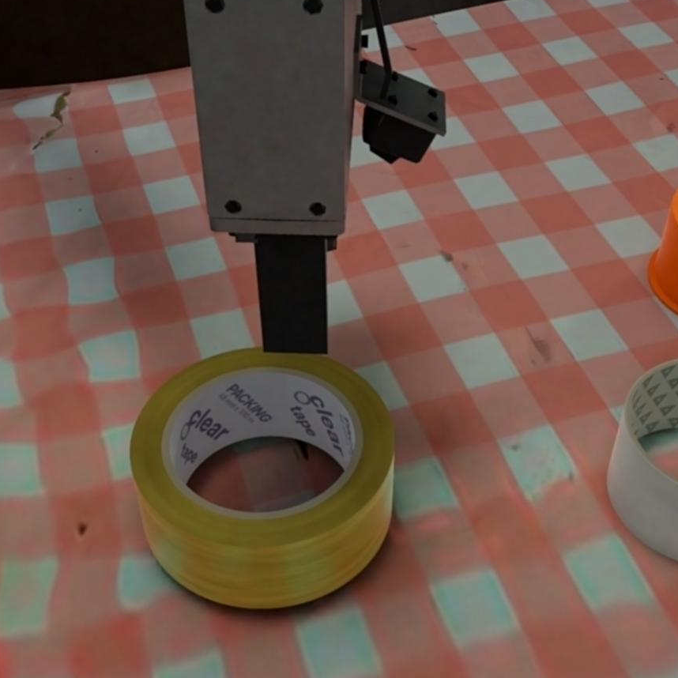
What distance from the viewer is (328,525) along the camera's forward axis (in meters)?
0.424

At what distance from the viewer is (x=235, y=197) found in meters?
0.345

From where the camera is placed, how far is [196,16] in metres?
0.304

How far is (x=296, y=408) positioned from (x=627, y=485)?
14.7cm

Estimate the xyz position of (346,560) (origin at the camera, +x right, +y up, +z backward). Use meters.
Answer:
(0.003, -0.089, -0.444)

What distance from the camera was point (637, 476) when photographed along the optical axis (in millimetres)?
453

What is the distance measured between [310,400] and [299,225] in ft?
0.496

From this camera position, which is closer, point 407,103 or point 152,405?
point 407,103

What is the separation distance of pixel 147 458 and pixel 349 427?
8.6 centimetres

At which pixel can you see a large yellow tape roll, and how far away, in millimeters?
[177, 536], 429 millimeters

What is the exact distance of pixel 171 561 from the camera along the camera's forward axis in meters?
0.447

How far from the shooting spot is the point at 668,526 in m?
0.451

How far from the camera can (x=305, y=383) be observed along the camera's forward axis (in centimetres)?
48.3

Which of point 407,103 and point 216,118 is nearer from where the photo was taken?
point 216,118

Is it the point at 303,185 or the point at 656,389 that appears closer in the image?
the point at 303,185

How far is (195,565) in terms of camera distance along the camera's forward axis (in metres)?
0.436

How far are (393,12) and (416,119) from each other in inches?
26.61

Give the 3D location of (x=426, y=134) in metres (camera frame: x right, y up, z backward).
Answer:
(0.031, 0.073, -0.399)
